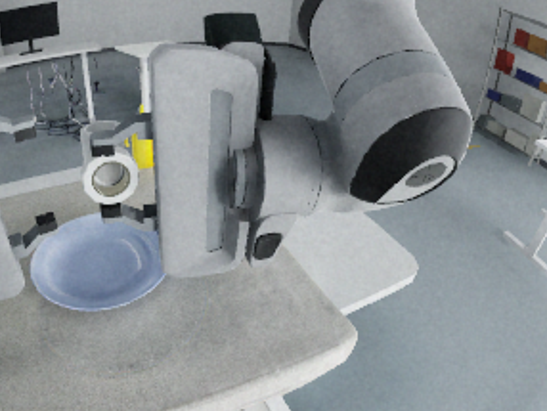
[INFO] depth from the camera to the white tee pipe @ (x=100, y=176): 264 mm
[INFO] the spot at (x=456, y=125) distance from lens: 201 mm
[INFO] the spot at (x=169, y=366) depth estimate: 344 mm
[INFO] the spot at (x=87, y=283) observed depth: 412 mm
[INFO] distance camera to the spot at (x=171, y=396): 313 mm
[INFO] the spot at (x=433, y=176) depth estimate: 235 mm
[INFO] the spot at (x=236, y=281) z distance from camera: 469 mm
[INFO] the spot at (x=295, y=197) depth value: 269 mm
